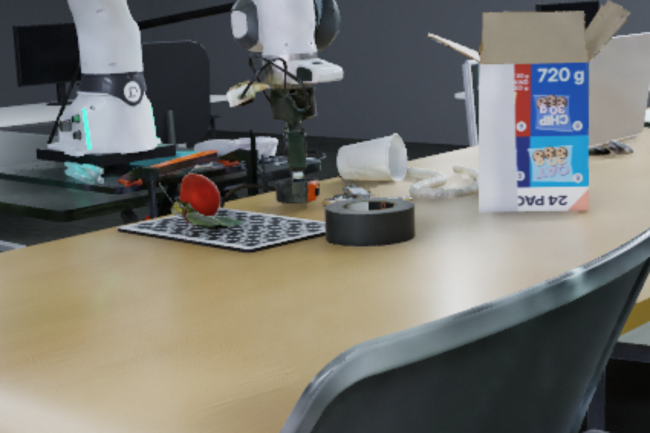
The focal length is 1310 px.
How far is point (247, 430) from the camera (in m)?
1.065
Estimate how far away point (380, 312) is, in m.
1.426
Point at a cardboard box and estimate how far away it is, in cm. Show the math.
Location: (540, 162)
Opposite edges: (527, 12), (547, 210)
Size in pixels = sqrt((547 - 527)^2 + (210 - 12)^2) = 199 px
Actual size: about 29.9 cm
Depth = focal length * actual size / size in pixels = 1310 * 29.9 / 199 = 196.8 cm
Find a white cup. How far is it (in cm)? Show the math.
Location: (390, 152)
Opposite edges: (336, 157), (406, 157)
Size in pixels = 406 - 336 = 70 px
Actual size: about 13.0 cm
Depth = focal length * actual size / size in pixels = 1310 * 13.0 / 70 = 243.3 cm
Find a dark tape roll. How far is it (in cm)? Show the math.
Location: (390, 224)
Opposite edges: (326, 221), (414, 221)
Size in pixels = 414 - 326 = 88 px
Actual size: about 12.2 cm
Depth = focal length * actual size / size in pixels = 1310 * 12.2 / 88 = 181.6 cm
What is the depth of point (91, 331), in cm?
139.8
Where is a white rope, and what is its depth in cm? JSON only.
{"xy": [430, 187], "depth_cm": 224.0}
